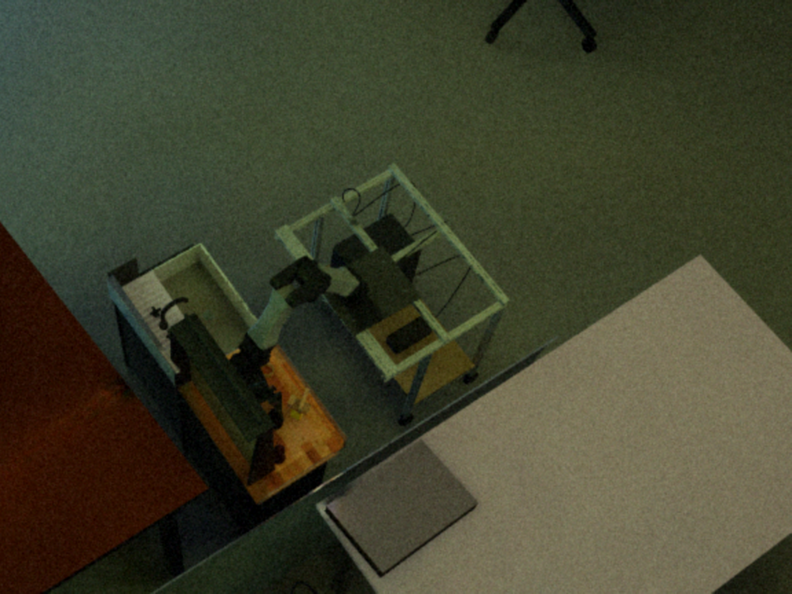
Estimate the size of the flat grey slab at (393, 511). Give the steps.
Physical size ≈ 30.6 cm
Endpoints: (352, 542), (449, 471)
Apparent size = √((449 − 352)² + (542 − 471)²) = 120 px
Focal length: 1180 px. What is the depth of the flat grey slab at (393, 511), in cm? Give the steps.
Depth = focal length × physical size / apparent size = 1180 × 30.6 / 120 = 300.9 cm
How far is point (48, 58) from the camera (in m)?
4.37
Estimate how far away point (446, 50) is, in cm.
443.7
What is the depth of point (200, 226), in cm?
406.4
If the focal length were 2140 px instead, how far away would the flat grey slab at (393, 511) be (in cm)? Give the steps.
Depth = focal length × physical size / apparent size = 2140 × 30.6 / 120 = 545.7 cm
